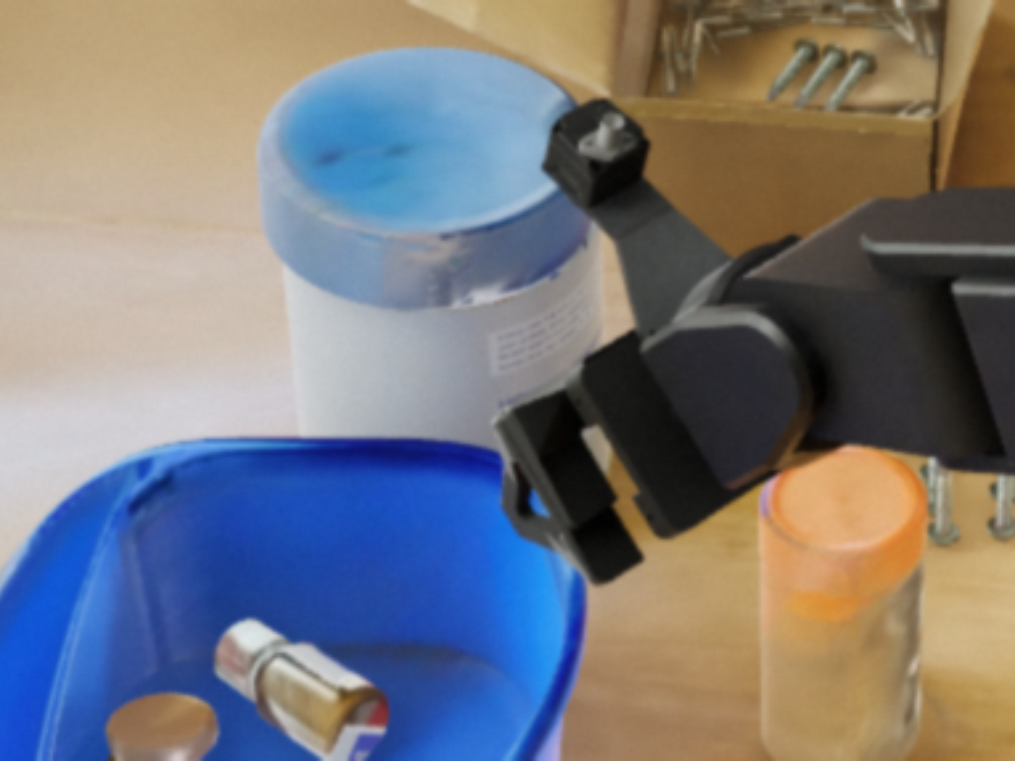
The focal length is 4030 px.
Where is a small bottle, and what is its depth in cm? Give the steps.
Location: (286, 696)
Edges: (256, 662), (378, 742)
Size in pixels = √((378 − 256)² + (742 − 662)²) = 146 px
Actual size ≈ 5.6 cm
Distance = focal length × actual size / size in pixels = 4030 × 5.6 / 146 = 154.6 cm
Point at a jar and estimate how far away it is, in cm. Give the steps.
Location: (836, 696)
Edges: (761, 660), (922, 660)
Size in pixels = 922 − 761 = 161 px
Actual size ≈ 6.0 cm
Distance = focal length × actual size / size in pixels = 4030 × 6.0 / 161 = 150.2 cm
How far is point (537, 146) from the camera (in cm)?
156.7
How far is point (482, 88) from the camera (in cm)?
159.6
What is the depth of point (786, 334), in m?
1.249
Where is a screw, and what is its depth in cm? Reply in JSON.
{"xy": [1000, 532], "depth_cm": 163.2}
